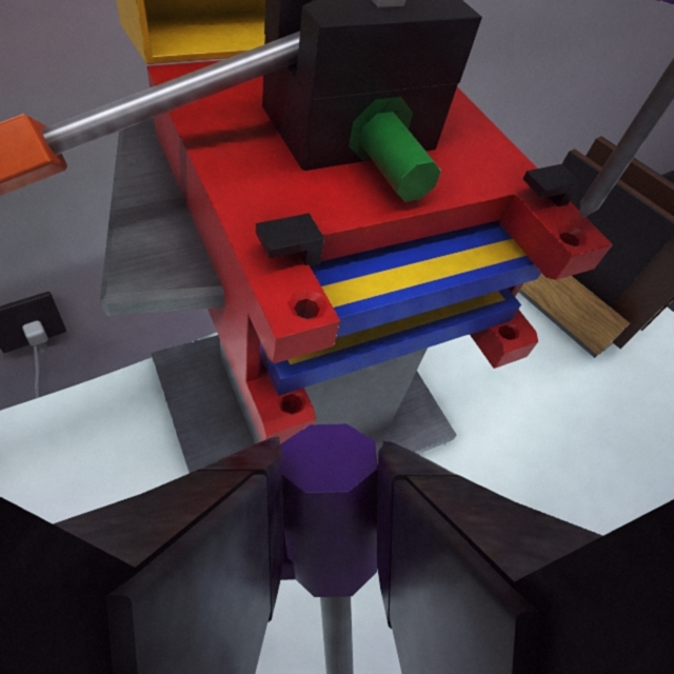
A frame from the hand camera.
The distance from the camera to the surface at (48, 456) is 34.1cm.
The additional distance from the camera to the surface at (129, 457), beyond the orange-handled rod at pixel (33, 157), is 18.3cm.
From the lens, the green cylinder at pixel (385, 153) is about 18.5cm away.
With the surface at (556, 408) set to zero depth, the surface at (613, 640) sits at -39.3cm.
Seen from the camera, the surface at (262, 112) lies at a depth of 21.7cm.
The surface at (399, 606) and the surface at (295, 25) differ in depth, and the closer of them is the surface at (399, 606).
